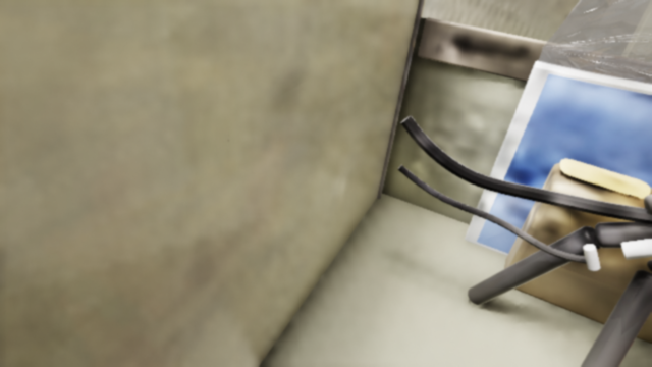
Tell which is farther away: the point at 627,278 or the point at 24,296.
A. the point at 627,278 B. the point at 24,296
A. the point at 627,278
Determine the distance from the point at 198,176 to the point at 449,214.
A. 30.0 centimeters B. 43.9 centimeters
A. 30.0 centimeters
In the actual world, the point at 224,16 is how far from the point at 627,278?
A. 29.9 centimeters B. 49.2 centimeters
A. 29.9 centimeters
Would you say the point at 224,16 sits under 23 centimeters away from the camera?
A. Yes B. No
A. Yes
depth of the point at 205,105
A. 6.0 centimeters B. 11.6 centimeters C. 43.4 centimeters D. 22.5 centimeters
B. 11.6 centimeters
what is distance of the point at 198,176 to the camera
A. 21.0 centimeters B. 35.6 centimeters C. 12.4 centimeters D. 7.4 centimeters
C. 12.4 centimeters
